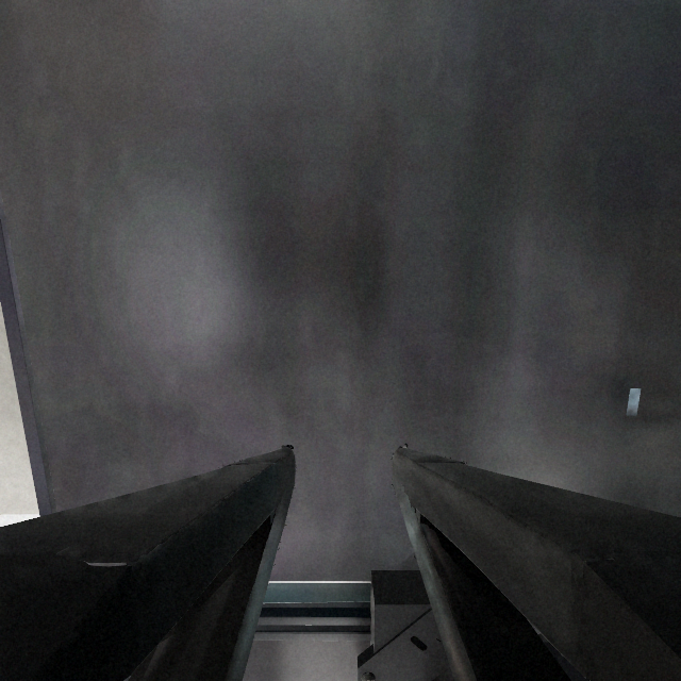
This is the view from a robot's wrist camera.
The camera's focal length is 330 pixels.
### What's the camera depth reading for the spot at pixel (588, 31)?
7.0 inches.

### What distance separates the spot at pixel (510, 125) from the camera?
7.4 inches.

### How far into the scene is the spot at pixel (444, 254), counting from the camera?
7.8 inches.

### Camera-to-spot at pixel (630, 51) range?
7.1 inches.

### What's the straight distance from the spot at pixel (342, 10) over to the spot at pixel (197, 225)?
5.6 inches.

